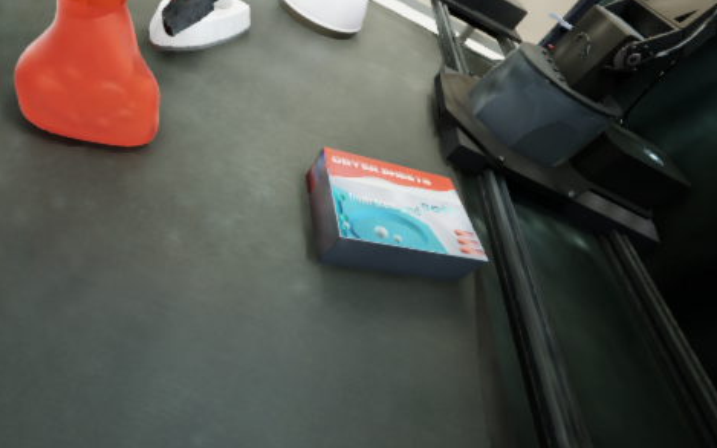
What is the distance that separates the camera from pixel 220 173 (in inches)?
9.86

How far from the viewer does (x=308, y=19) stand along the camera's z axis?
1.464 feet

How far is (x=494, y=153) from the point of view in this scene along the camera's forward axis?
0.409 meters

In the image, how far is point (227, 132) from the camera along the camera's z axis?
27.7 centimetres

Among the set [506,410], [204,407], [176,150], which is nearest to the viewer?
[204,407]

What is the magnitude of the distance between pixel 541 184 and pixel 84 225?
408mm

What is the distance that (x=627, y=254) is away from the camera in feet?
1.487

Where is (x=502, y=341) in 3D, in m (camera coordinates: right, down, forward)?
(0.095, 0.082, 0.306)

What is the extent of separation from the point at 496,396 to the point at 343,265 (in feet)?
0.416

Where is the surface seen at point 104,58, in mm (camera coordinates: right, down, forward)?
(-137, -89, 167)

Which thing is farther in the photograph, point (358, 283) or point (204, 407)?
point (358, 283)

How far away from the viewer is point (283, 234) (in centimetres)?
25.1

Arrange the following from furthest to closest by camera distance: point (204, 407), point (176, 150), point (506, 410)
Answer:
1. point (506, 410)
2. point (176, 150)
3. point (204, 407)

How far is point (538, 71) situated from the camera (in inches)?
15.63

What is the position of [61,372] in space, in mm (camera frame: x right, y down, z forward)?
(-131, 64, 144)

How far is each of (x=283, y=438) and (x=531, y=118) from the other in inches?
14.66

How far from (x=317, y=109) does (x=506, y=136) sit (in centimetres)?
20.8

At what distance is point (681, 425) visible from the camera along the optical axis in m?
0.358

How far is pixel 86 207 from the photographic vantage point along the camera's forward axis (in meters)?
0.185

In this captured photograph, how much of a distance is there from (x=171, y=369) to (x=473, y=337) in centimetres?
20.3

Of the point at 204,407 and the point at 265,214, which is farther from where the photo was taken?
the point at 265,214

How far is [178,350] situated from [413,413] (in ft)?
0.447
